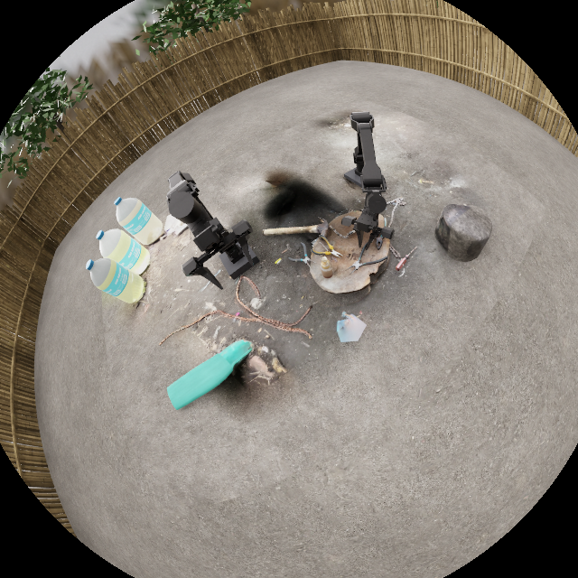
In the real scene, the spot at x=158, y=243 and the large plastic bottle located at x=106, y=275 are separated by 436 millimetres, point to point.
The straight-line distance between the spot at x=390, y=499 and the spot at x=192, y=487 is 771 millimetres.
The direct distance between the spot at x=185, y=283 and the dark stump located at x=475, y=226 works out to 1297 millimetres.
